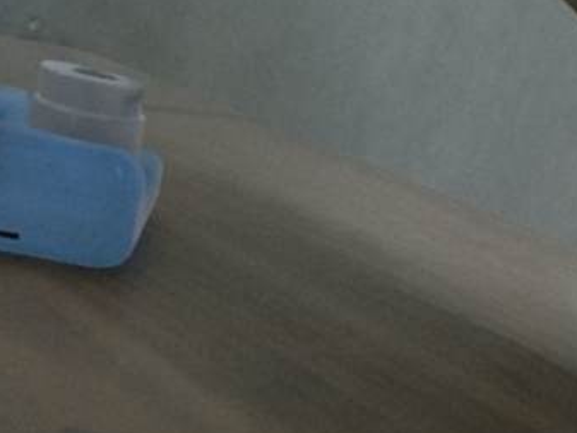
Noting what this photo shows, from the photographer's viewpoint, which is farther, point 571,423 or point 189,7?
point 189,7

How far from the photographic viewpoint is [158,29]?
686mm

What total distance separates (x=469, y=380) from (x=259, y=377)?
0.054 m

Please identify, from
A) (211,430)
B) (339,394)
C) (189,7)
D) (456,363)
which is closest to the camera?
(211,430)

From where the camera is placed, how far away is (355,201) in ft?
1.053

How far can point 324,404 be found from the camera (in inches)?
5.30

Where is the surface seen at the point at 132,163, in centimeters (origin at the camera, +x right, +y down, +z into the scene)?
(-3.7, -1.3, 17.2)

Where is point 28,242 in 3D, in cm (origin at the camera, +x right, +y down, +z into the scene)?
(-6.0, 0.6, 16.8)

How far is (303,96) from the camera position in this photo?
86.1 centimetres

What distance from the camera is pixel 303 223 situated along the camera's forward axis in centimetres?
26.2

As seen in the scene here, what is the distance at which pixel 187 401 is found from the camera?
0.126 metres

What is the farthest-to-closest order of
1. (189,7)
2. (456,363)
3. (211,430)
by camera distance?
(189,7) > (456,363) > (211,430)

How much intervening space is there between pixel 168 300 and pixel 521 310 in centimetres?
12.0

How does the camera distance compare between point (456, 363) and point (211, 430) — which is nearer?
point (211, 430)

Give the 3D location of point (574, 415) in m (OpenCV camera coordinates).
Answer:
(0.068, 0.047, 0.154)

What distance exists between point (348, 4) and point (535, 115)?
668 millimetres

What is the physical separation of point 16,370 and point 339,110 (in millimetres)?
822

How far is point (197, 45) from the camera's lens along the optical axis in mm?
724

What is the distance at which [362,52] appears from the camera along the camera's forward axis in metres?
0.911

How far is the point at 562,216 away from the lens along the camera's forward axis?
1.713m

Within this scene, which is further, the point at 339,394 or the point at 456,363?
the point at 456,363

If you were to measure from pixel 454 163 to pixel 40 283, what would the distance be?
43.30 inches

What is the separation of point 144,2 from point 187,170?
0.417 metres
